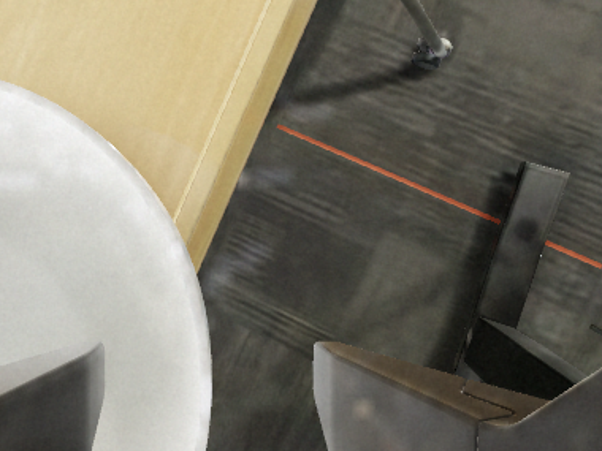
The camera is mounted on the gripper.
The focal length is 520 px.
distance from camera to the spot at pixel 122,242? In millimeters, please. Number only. 192
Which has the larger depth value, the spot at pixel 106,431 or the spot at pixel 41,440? spot at pixel 106,431
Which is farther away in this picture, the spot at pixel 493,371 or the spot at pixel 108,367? spot at pixel 493,371
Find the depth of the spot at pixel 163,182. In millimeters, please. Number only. 198
